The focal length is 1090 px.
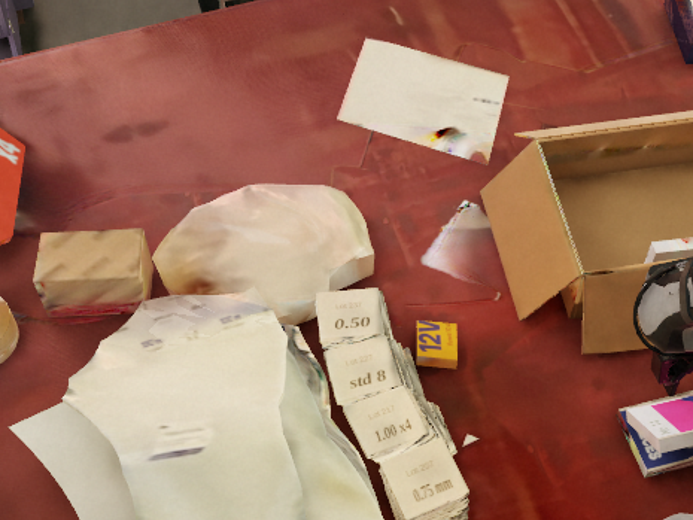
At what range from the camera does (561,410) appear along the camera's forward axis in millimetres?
1566

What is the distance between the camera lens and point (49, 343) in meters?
1.634

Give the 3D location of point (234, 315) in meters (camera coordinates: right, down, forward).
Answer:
(-0.153, 0.075, 1.489)

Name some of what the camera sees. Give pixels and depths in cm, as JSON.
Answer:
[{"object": "white paper sheet", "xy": [437, 93], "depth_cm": 191.9}, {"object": "mailer bag", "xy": [182, 370], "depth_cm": 142.0}, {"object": "white packet", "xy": [386, 432], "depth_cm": 143.8}]

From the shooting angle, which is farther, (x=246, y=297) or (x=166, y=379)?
(x=246, y=297)

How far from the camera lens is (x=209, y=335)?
4.813ft

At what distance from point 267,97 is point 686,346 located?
930 millimetres

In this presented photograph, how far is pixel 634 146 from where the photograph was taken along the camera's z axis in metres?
1.761

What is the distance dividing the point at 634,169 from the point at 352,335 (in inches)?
23.83

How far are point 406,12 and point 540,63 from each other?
27.3cm

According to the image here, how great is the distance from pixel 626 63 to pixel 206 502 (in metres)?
1.133

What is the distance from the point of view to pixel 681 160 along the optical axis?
1811mm

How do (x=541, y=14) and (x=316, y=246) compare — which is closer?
(x=316, y=246)

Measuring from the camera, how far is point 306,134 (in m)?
1.869

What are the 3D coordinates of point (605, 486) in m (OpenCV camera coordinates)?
(0.350, 0.306, 1.501)

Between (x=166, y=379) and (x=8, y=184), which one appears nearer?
(x=166, y=379)

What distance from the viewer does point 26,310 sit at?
1668 mm

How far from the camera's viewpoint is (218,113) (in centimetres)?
189.9
